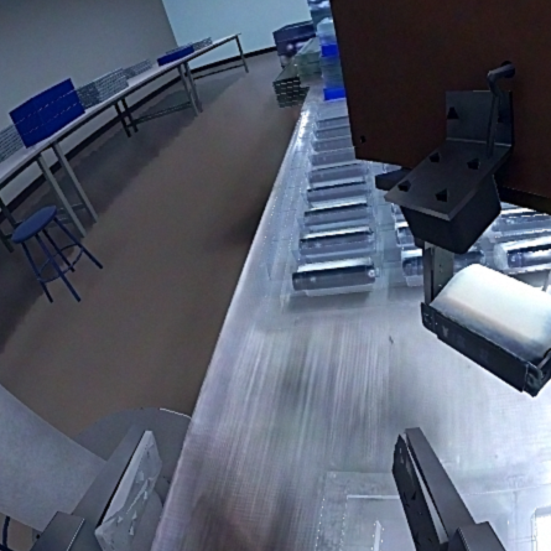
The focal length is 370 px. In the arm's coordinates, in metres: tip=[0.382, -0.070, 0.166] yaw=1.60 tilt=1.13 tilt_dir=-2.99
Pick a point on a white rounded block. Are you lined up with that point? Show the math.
White rounded block: pixel (494, 321)
Going straight down, the gripper lands at: (341, 530)
Gap right in the image: about 0.089 m
Gap up in the image: about 0.057 m
Image right, in the arm's axes = (cos(yaw), sin(yaw)) = (cos(1.60), sin(1.60)) = (-0.029, 1.000)
Image up, in the arm's axes = (-sin(yaw), cos(yaw)) = (-1.000, -0.029)
Move = gap right * image right + gap up * image up = 0.089 * (-0.029, 1.000) + 0.057 * (-1.000, -0.029) = (-0.060, 0.087) m
Goal = tip + move = (0.382, -0.070) + (-0.060, 0.087) = (0.322, 0.017) m
Length of the move = sqrt((-0.060)^2 + 0.087^2) = 0.106 m
Lined up (within 0.02 m)? 0.106 >= 0.02, so no
